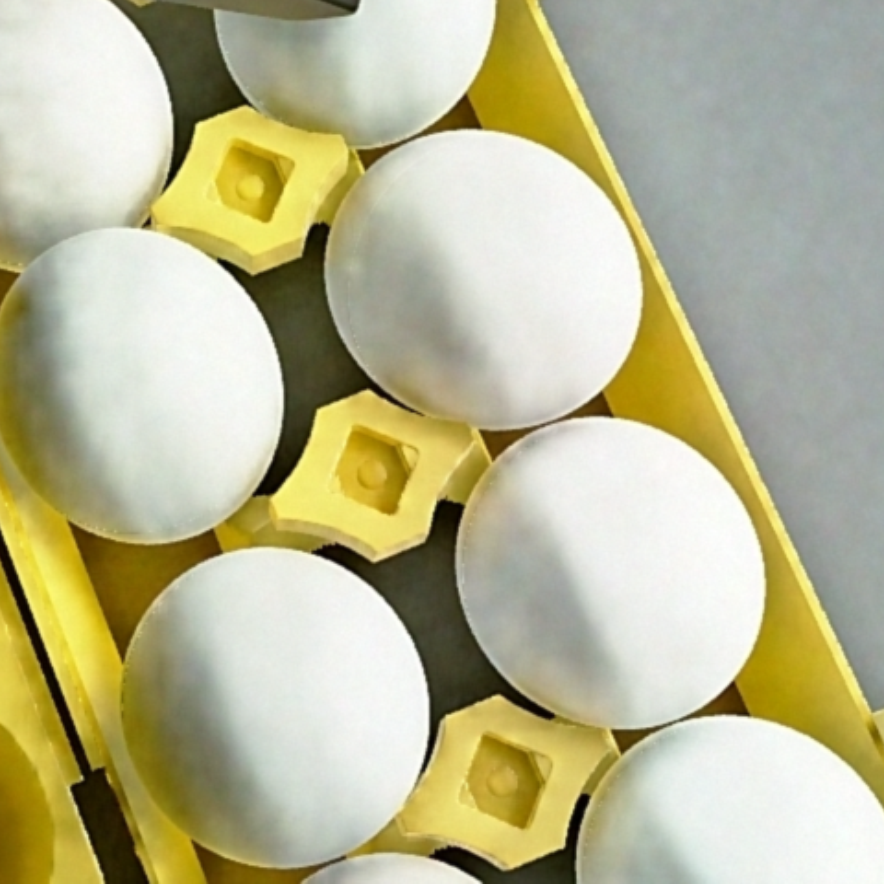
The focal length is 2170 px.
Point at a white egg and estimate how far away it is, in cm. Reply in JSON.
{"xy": [258, 673], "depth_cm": 25.8}
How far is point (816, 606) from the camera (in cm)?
28.0
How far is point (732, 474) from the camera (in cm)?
28.8
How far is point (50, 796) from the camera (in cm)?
27.5
